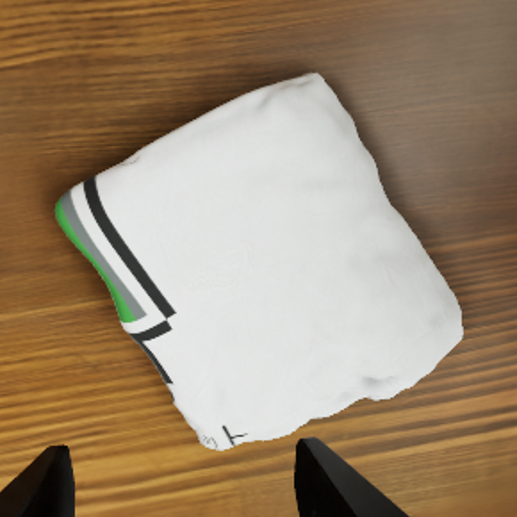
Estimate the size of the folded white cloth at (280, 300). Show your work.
Real size ≈ 17.4 cm
Edges: (180, 127), (343, 409)
Apparent size = √((343 - 180)² + (409 - 127)²) = 326 px
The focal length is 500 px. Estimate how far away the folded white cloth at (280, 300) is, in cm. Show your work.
Depth = focal length · real size / apparent size = 500 · 17.4 / 326 = 26.7 cm
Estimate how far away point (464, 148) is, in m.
0.266
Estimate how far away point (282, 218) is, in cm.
23.5
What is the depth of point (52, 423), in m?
0.300
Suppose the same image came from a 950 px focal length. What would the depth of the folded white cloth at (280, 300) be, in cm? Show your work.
Depth = focal length · real size / apparent size = 950 · 17.4 / 326 = 50.7 cm
